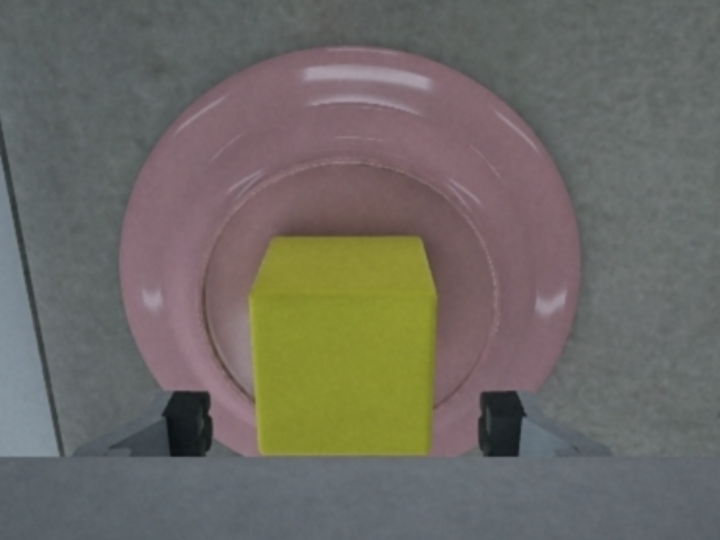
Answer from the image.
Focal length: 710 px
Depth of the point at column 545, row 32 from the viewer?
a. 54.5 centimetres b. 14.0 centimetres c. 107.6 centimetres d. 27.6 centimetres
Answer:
d
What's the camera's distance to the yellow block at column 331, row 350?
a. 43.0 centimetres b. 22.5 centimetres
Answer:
b
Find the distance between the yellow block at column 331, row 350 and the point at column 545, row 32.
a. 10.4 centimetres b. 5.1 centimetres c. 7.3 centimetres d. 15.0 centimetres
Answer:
d
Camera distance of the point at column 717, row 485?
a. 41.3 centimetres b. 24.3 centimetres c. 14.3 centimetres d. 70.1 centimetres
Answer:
c
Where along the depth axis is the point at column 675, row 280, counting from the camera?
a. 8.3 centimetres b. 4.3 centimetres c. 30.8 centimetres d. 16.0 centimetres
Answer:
c
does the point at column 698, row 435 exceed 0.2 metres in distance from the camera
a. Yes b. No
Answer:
a
